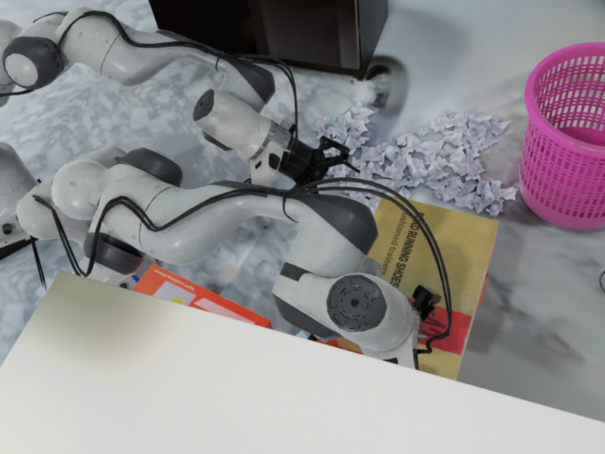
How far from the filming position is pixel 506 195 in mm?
1738

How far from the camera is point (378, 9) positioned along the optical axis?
2.034 meters

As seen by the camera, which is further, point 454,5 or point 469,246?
point 454,5

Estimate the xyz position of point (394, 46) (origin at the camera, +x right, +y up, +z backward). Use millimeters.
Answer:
(275, 541, -2099)

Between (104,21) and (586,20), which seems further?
(586,20)

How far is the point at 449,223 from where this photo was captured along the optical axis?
1.296 m

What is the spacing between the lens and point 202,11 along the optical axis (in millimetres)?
1971

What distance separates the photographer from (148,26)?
227.9cm

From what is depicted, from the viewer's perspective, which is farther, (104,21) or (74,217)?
(104,21)

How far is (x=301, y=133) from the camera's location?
1.941m

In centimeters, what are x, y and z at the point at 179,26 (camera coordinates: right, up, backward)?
(-35.9, 58.5, -205.1)

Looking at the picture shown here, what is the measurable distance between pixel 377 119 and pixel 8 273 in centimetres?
105.2

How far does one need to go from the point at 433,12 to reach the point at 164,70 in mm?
850

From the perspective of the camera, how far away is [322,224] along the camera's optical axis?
0.901 m

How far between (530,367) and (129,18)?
1.664 metres

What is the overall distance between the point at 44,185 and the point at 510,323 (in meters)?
1.030

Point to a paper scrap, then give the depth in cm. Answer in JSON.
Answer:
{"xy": [497, 191], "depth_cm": 175.3}

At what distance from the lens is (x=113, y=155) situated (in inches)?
55.80

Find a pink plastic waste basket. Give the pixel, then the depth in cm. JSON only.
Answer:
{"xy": [559, 159], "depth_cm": 178.9}
